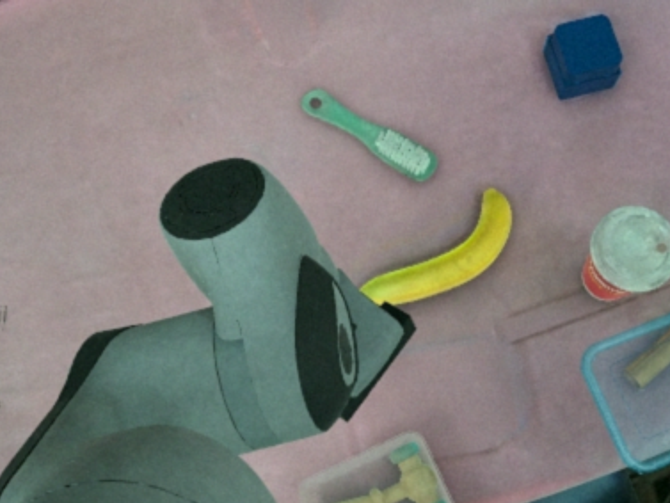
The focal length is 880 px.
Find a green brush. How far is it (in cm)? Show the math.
Position in the image: (406, 162)
Opposite edges: (302, 98), (433, 171)
Size in the image = √((433 − 302)² + (171 − 98)²) = 150 px
True size ≈ 17.2 cm
Depth = focal length × true size / size in the image = 880 × 17.2 / 150 = 100.9 cm
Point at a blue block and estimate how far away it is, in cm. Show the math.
Position in the image: (567, 52)
Opposite edges: (547, 65), (619, 47)
Size in the image = √((619 − 547)² + (65 − 47)²) = 74 px
True size ≈ 8.5 cm
Depth = focal length × true size / size in the image = 880 × 8.5 / 74 = 101.1 cm
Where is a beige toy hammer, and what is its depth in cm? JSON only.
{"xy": [411, 486], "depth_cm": 85.1}
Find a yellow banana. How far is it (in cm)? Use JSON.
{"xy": [406, 288], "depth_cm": 90.8}
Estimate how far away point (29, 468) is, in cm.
38.2
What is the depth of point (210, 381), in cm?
51.5
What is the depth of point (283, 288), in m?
0.529
